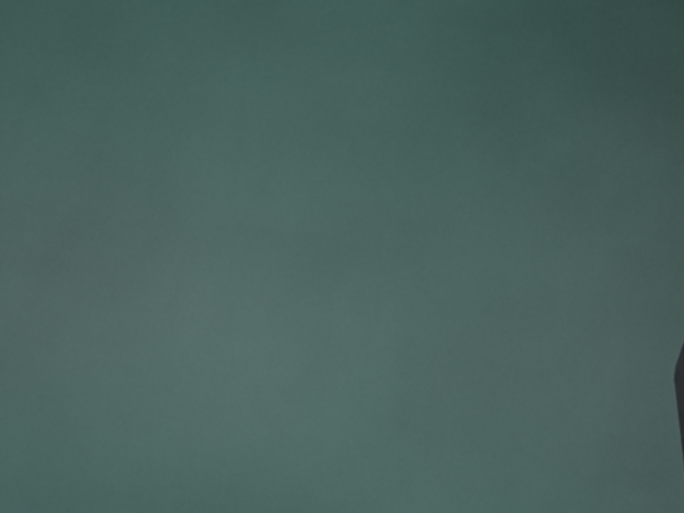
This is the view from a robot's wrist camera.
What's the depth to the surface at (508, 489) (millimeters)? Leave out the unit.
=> 731
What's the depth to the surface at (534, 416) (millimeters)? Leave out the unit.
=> 741
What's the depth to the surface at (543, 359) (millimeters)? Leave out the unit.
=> 749
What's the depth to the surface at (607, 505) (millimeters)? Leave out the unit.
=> 724
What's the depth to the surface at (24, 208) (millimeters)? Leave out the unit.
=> 799
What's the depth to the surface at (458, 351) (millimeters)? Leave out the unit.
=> 754
